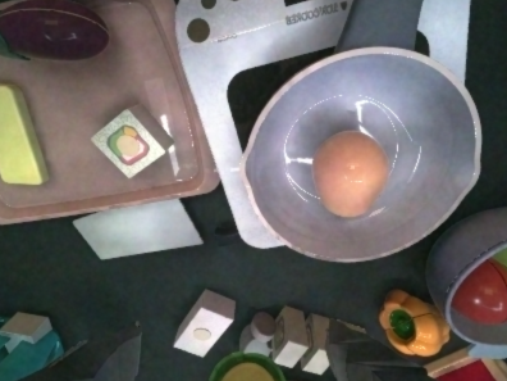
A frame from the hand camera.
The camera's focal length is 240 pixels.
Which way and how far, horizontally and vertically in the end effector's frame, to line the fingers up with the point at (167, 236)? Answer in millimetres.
73 mm left; 31 mm down
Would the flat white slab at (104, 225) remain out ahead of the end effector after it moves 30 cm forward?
No
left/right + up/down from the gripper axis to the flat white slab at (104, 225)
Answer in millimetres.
130 mm left; 21 mm down
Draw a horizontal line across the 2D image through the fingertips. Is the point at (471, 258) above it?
Yes
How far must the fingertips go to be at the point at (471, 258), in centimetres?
17.9 cm
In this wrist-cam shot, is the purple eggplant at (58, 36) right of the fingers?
No
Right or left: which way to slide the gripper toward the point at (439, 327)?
Right
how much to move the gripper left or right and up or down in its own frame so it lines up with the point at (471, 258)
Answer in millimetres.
157 mm right; 23 mm down
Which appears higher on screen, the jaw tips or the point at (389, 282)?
The point at (389, 282)
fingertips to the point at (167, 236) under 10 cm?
No
